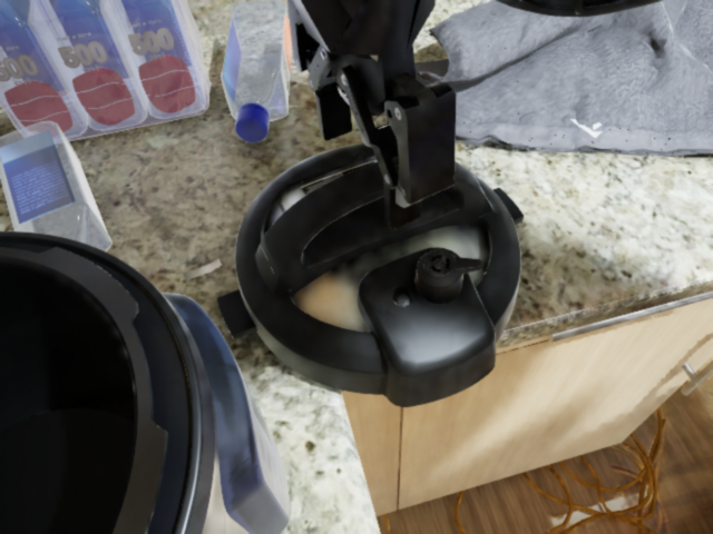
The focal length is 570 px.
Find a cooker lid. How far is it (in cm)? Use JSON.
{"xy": [348, 333], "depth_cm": 38.4}
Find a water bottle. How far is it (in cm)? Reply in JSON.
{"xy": [246, 68], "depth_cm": 54.3}
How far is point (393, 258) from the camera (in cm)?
41.3
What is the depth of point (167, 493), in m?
0.199
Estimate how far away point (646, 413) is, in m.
0.976
